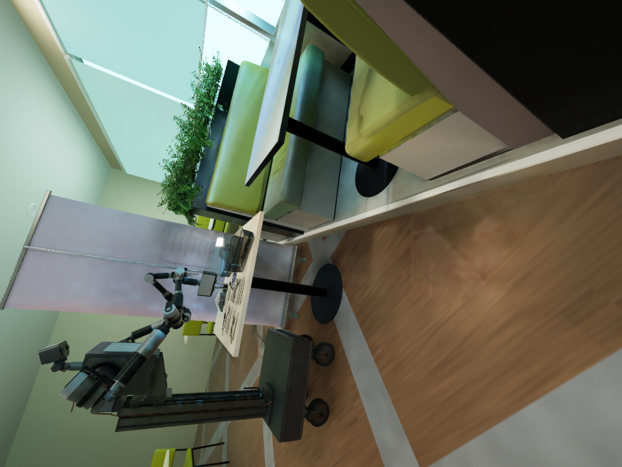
<question>So how far away from us is the translucent cutlery tray at pixel 234,255 in this picture in meters? Return JSON.</question>
<answer>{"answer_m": 1.607}</answer>
<question>which of pixel 275,374 and pixel 474,235 does the camera see from farther away
Return JSON.</question>
<answer>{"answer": "pixel 275,374"}</answer>
<question>Give me the range from the camera to pixel 491,24. (in meters) Return JSON.</question>
<answer>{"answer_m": 0.508}</answer>
